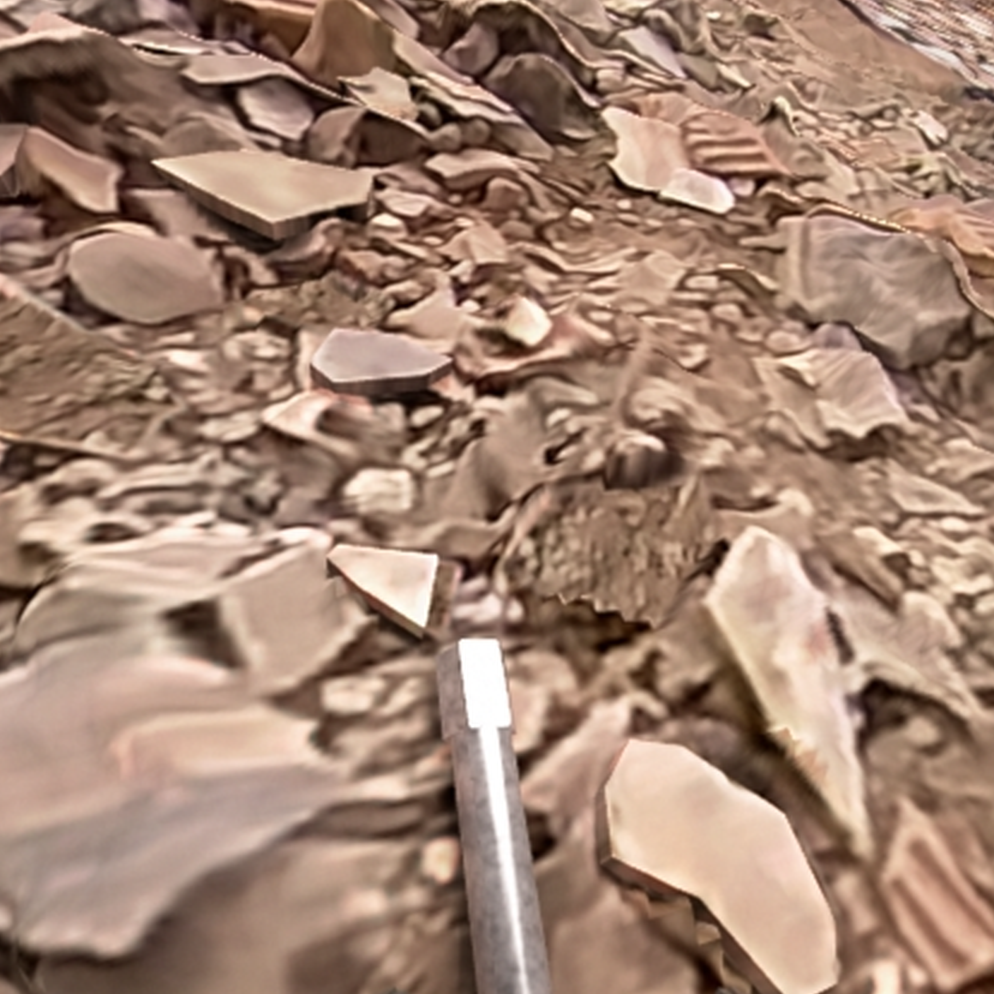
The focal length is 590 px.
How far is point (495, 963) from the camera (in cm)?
11.6
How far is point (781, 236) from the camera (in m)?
0.346
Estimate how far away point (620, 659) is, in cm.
17.3
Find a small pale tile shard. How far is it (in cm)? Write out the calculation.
Location: (378, 579)
Edge pixels: (343, 580), (429, 596)
Size in pixels = √((429 - 343)² + (596 - 580)²) = 87 px
Actual size ≈ 2.4 cm
Depth = focal length · actual size / size in pixels = 590 · 2.4 / 87 = 16.3 cm
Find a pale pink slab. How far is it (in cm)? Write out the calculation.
Location: (663, 836)
Edge pixels: (610, 770), (835, 958)
Size in pixels = √((835 - 610)² + (958 - 770)²) = 293 px
Actual size ≈ 6.6 cm
Depth = focal length · actual size / size in pixels = 590 · 6.6 / 293 = 13.3 cm
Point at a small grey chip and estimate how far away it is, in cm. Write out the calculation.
Location: (349, 351)
Edge pixels: (312, 358), (450, 373)
Size in pixels = √((450 - 312)² + (373 - 358)²) = 139 px
Actual size ≈ 4.7 cm
Depth = focal length · actual size / size in pixels = 590 · 4.7 / 139 = 19.9 cm
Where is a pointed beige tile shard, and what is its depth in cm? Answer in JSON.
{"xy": [265, 183], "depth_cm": 24.1}
